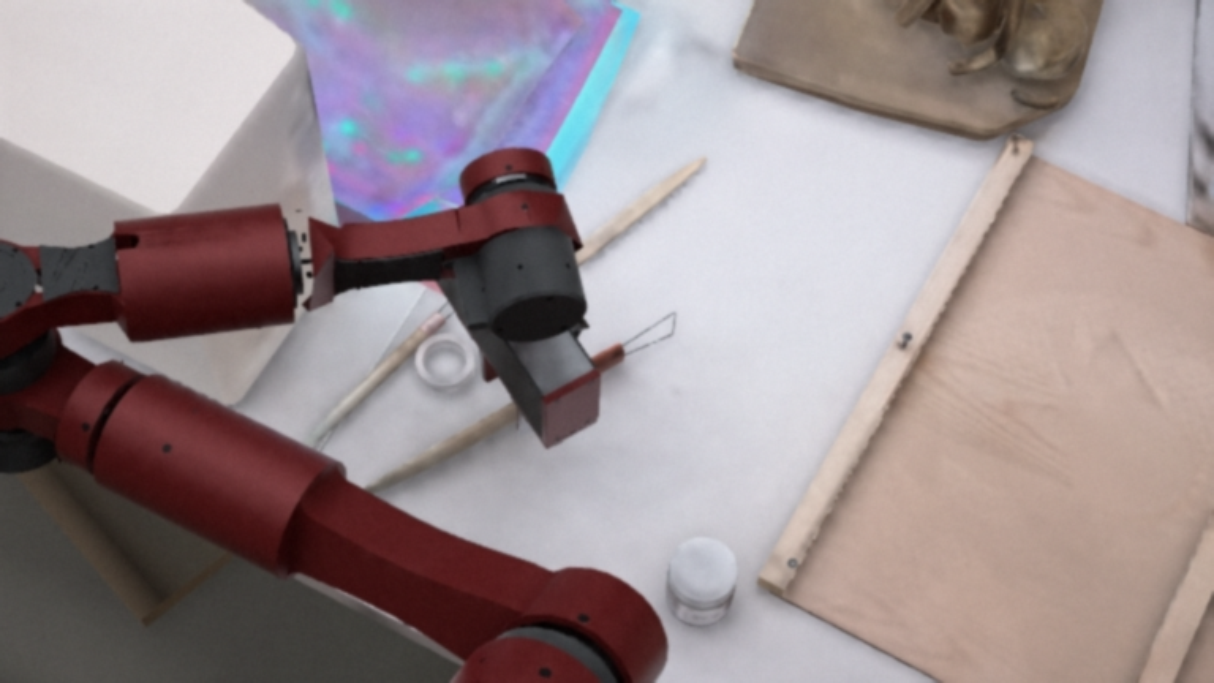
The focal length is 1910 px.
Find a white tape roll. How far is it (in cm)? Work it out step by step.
Location: (435, 340)
Edges: (444, 333), (444, 393)
Span in pixels = 393 − 333 = 60 px
True span ≈ 4.7 cm
Distance = focal length × true span / span in pixels = 1910 × 4.7 / 60 = 149.6 cm
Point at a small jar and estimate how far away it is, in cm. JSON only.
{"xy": [708, 618], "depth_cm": 136.7}
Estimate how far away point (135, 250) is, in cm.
106.6
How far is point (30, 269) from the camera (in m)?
1.076
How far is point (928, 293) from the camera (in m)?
1.493
